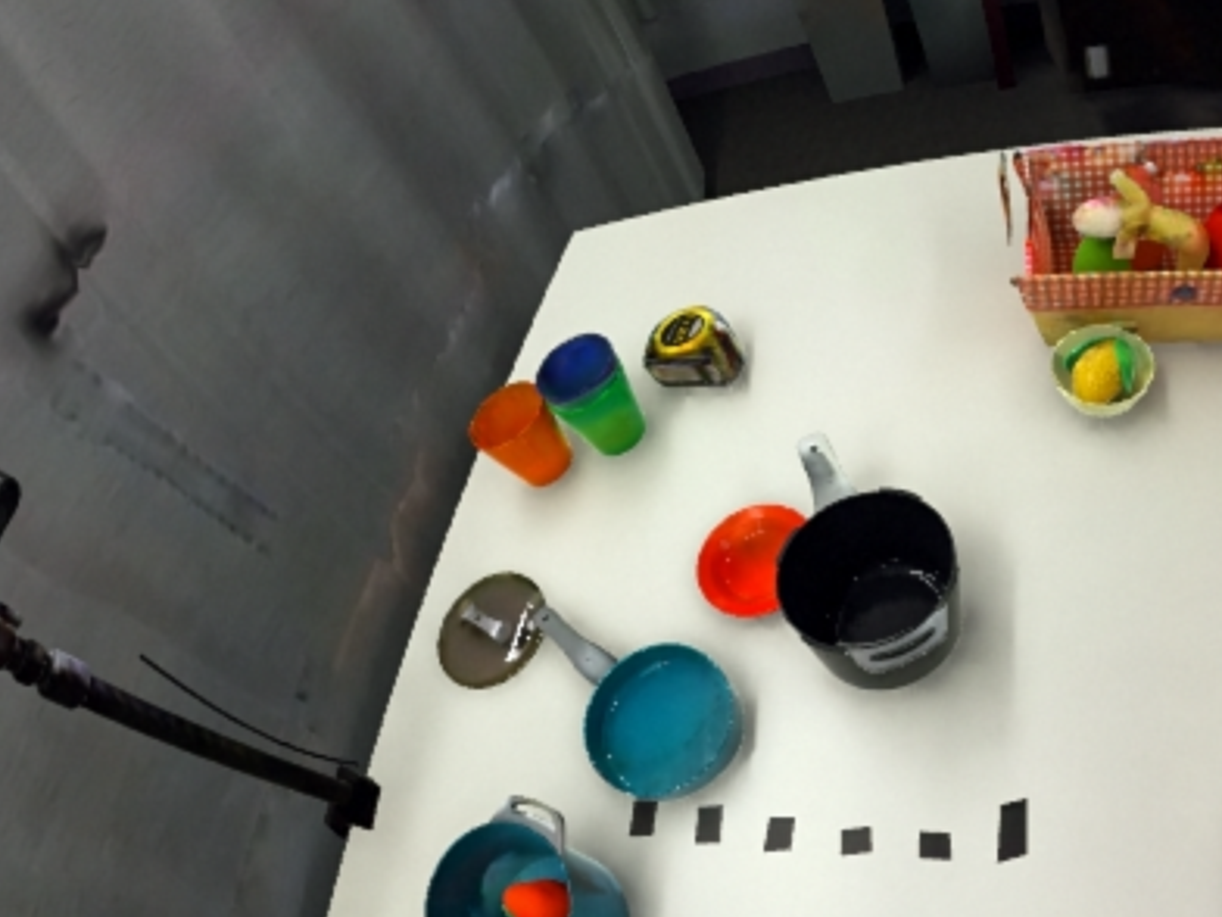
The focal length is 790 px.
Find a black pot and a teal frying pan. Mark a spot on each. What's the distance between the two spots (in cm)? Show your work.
Black pot: pixel (868, 575), depth: about 56.1 cm
Teal frying pan: pixel (646, 734), depth: about 54.7 cm
Difference in the image plane: about 19.7 cm
Depth difference = 56.1 - 54.7 = 1.4 cm
Straight-line distance = sqrt(difference in the image plane^2 + depth difference^2) = sqrt(19.7^2 + 1.4^2) = 19.7 cm
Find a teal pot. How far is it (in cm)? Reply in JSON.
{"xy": [466, 881], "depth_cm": 46.9}
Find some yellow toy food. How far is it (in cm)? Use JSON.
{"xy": [1092, 360], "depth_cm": 54.2}
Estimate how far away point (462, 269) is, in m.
1.250
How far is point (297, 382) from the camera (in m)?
0.912
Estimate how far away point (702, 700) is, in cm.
54.9
